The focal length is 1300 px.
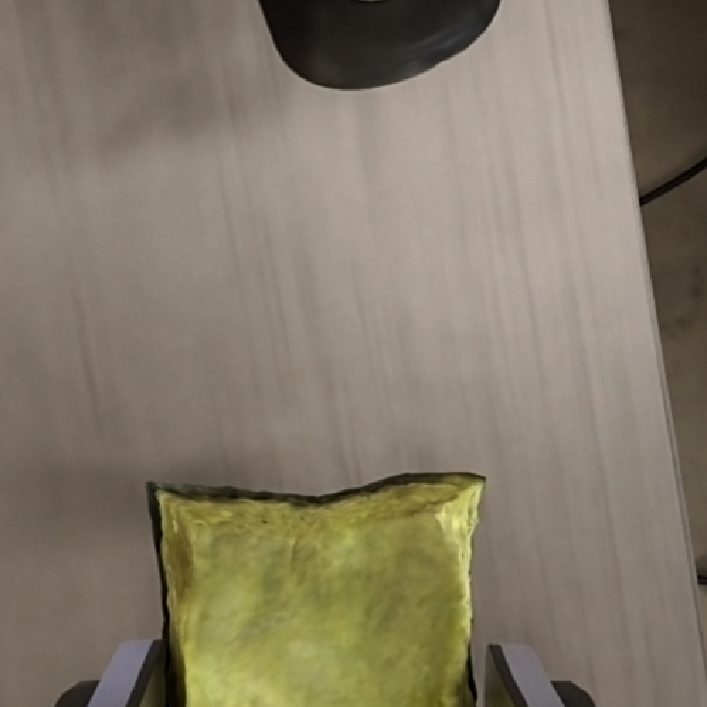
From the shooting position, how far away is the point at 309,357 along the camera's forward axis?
25.4 centimetres

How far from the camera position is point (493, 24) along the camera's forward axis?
0.818ft

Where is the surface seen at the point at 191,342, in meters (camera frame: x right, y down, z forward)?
(-0.031, -0.002, 0.252)

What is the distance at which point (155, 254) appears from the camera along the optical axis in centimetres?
25.0

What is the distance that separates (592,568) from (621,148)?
8.4cm

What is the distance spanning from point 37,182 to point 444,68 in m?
0.081

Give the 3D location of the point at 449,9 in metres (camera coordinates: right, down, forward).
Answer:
(0.012, -0.042, 0.159)

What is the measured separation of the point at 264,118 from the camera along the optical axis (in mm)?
248

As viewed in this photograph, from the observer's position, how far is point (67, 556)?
25.5 cm

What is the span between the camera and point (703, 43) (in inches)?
44.92

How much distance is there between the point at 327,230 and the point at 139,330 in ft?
0.136

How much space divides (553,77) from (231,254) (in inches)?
2.79

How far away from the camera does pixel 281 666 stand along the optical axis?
191 mm

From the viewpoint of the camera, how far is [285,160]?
249 millimetres

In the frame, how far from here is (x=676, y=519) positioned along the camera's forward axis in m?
0.262

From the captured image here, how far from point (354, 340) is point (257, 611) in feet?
0.259

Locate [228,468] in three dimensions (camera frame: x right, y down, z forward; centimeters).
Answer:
(-2.5, 2.3, 25.5)
